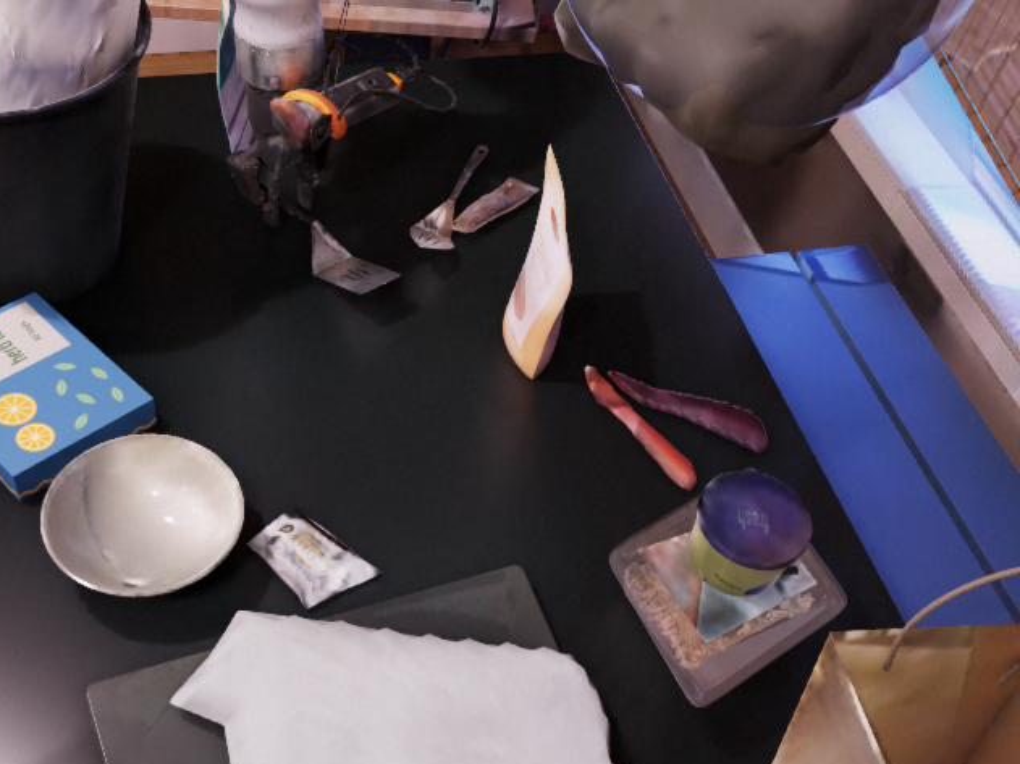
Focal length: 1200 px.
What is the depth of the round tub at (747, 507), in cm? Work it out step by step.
Physical span ≈ 9.3 cm
Opposite edges: (705, 487), (803, 552)
Apparent span = √((803 - 705)² + (552 - 487)²) = 118 px
Distance = focal length · physical span / apparent span = 1200 · 9.3 / 118 = 94.6 cm
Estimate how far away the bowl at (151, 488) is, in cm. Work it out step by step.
Physical span ≈ 17.0 cm
Opposite edges: (40, 516), (243, 516)
Apparent span = 243 - 40 = 203 px
Distance = focal length · physical span / apparent span = 1200 · 17.0 / 203 = 100.5 cm
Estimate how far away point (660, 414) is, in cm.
121.6
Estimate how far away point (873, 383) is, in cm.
171.4
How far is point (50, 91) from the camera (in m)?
1.059
